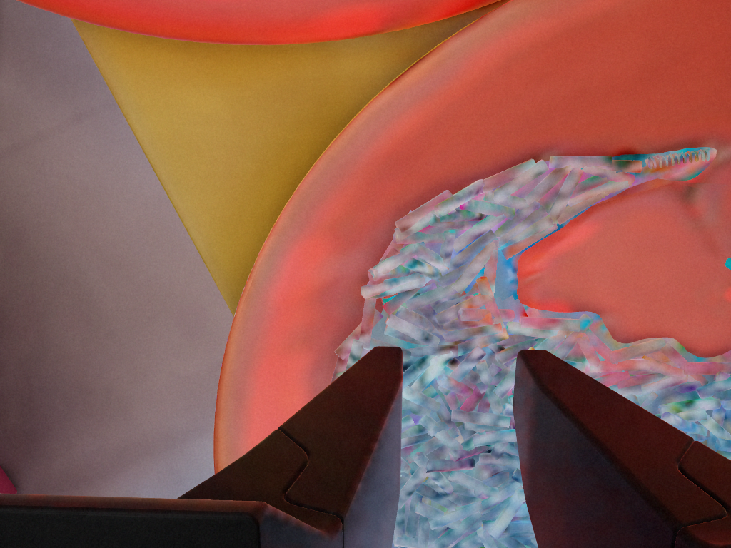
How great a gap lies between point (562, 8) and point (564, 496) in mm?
83

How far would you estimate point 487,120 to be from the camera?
0.144 meters

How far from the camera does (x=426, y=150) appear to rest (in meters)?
0.143

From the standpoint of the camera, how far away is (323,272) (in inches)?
5.84

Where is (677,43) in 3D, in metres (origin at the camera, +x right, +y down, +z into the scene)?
(0.058, -0.043, 0.138)

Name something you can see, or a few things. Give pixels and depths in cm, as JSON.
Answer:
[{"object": "steel spring", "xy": [651, 165], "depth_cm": 15.2}]

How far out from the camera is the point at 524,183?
151 mm

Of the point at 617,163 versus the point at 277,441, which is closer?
the point at 277,441

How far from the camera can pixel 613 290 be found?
0.163m

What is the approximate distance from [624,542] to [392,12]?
0.299 ft

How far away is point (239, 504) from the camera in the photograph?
0.038m

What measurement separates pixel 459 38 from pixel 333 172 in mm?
32

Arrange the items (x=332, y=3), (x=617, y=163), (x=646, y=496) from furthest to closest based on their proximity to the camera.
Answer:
(x=617, y=163)
(x=332, y=3)
(x=646, y=496)

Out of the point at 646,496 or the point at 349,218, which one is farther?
the point at 349,218

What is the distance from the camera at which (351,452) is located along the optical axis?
2.85 inches

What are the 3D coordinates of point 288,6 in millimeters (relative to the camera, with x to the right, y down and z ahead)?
(-13, -45, 125)

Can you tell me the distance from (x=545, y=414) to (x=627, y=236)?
0.081 metres

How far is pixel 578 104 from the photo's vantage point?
14.6cm
